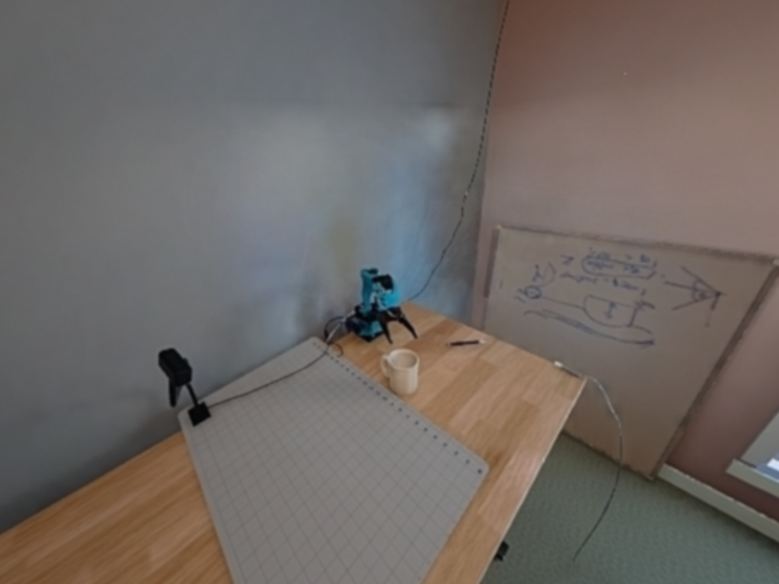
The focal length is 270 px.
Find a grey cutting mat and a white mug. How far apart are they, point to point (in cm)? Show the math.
Grey cutting mat: at (292, 501), depth ≈ 52.1 cm
White mug: at (402, 377), depth ≈ 69.2 cm
Offset across the image ≈ 30.3 cm
Depth offset = 69.2 - 52.1 = 17.1 cm
Total distance = √(offset across the image² + depth offset²) = √(30.3² + 17.1²) = 34.8 cm
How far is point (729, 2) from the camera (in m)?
0.77
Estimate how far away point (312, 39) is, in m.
0.74
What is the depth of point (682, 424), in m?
1.11
